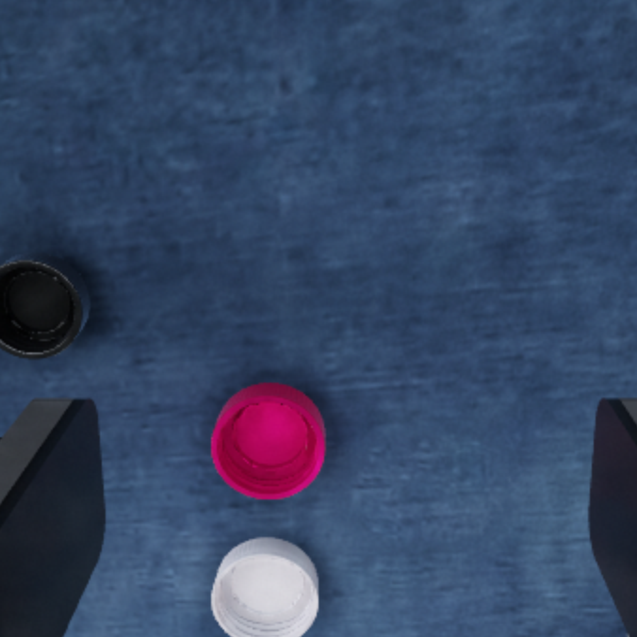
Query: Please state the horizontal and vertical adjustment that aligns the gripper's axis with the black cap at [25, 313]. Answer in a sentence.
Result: The sideways and vertical offset from the gripper's axis to the black cap at [25, 313] is 9.4 centimeters to the left and 3.2 centimeters down.
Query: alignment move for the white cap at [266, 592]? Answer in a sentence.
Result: Translate 2.6 centimeters to the left and 12.5 centimeters down.
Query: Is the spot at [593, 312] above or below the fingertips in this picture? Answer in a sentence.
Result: In the picture, the spot at [593, 312] is above the fingertips.
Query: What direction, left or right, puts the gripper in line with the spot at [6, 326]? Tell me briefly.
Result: Left.
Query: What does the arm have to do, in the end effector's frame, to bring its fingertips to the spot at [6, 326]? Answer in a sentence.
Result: In the end effector's own frame, reaching the spot at [6, 326] takes a move of 9.9 centimeters to the left, 3.5 centimeters down and 15.2 centimeters forward.
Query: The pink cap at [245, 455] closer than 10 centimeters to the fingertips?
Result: No.
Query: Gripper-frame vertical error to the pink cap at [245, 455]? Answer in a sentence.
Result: For the arm to point straight at the pink cap at [245, 455], its up/down shift in the tool frame is 7.7 centimeters down.
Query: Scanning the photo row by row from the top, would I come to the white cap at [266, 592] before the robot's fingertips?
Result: No.
